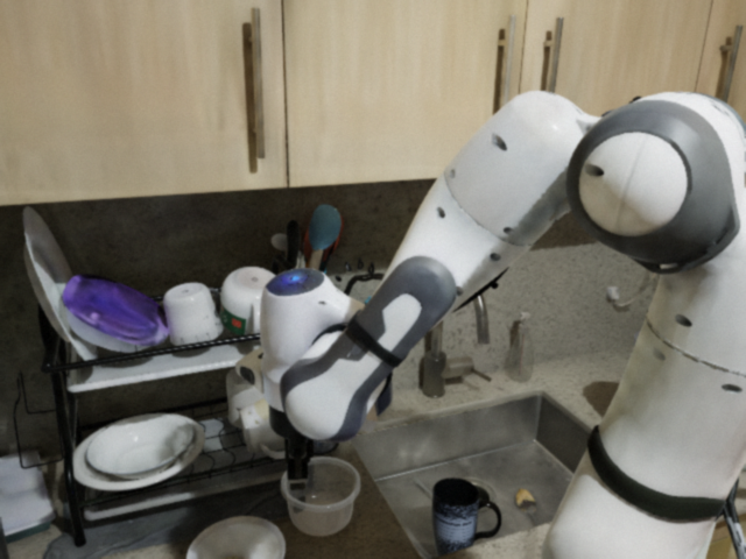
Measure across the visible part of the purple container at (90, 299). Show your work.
Physical span ≈ 17.9 cm
Edge pixels: (66, 285), (167, 335)
Apparent span = √((167 − 66)² + (335 − 285)²) = 113 px
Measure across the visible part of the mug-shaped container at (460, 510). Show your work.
Physical span ≈ 11.9 cm
Edge pixels: (432, 520), (492, 501)
Apparent span = √((492 − 432)² + (520 − 501)²) = 63 px
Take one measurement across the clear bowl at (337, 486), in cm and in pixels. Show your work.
Physical span ≈ 14.0 cm
Edge pixels: (320, 456), (320, 535)
Apparent span = 535 − 456 = 79 px
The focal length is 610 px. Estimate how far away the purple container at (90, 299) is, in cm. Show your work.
Distance = focal length × physical span / apparent span = 610 × 17.9 / 113 = 96.6 cm
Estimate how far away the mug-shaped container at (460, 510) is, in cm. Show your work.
Distance = focal length × physical span / apparent span = 610 × 11.9 / 63 = 115.2 cm
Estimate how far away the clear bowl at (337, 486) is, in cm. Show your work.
Distance = focal length × physical span / apparent span = 610 × 14.0 / 79 = 108.1 cm
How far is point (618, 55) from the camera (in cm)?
107.3
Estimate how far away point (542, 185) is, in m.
0.50
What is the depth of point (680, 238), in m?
0.40
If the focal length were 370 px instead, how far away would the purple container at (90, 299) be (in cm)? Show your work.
Distance = focal length × physical span / apparent span = 370 × 17.9 / 113 = 58.6 cm
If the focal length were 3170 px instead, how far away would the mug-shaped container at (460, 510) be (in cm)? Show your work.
Distance = focal length × physical span / apparent span = 3170 × 11.9 / 63 = 598.8 cm
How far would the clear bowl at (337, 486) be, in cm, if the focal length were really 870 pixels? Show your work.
Distance = focal length × physical span / apparent span = 870 × 14.0 / 79 = 154.2 cm
